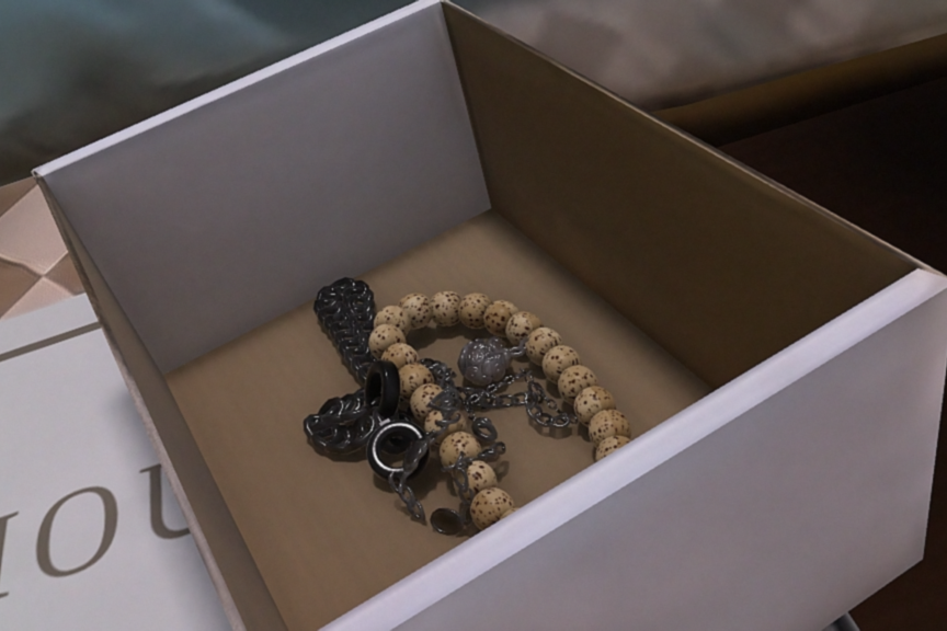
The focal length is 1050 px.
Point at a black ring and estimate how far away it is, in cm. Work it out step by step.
Location: (384, 380)
Opposite edges: (379, 415), (385, 360)
Span in the image = √((385 - 379)² + (415 - 360)²) = 55 px
Actual span ≈ 1.4 cm
Depth = focal length · actual span / span in the image = 1050 · 1.4 / 55 = 26.7 cm
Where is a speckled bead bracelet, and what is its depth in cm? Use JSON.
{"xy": [400, 318], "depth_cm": 27.8}
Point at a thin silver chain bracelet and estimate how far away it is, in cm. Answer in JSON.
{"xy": [411, 465], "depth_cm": 24.1}
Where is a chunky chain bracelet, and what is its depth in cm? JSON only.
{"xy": [348, 321], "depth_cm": 29.9}
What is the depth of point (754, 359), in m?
0.228
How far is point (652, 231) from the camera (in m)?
0.243
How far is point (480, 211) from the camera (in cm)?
33.4
